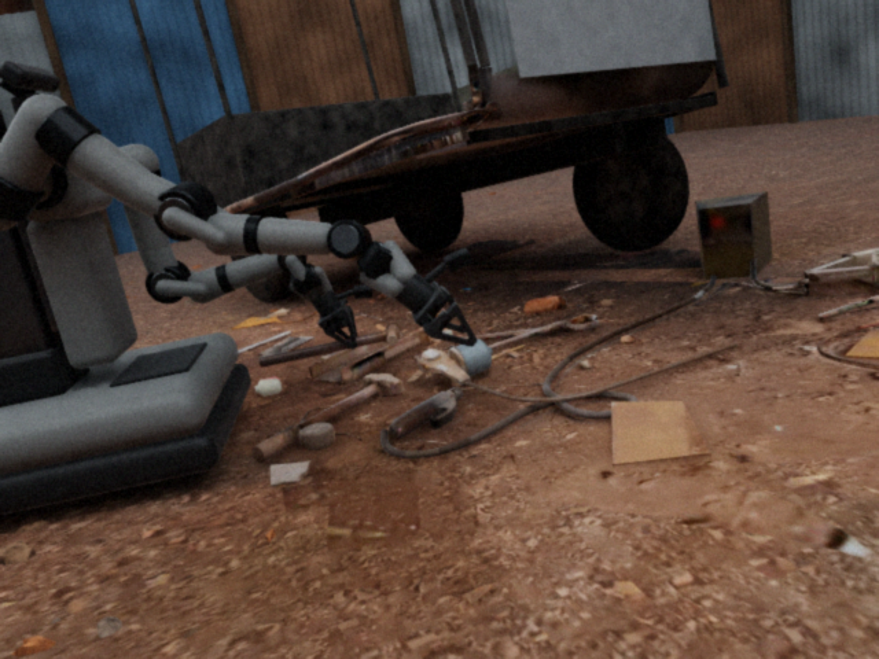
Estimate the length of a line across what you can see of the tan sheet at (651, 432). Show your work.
True size: about 13.4 cm
Endpoints: (612, 434), (697, 430)
Apparent size = sqrt((697 - 612)^2 + (434 - 430)^2) = 85 px
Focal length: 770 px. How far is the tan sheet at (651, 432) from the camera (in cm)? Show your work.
Depth = focal length * true size / apparent size = 770 * 13.4 / 85 = 121.4 cm
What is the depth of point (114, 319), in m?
1.484
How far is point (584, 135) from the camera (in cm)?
224.5
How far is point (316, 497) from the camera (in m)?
1.278
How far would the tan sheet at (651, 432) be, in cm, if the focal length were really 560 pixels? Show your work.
Depth = focal length * true size / apparent size = 560 * 13.4 / 85 = 88.3 cm
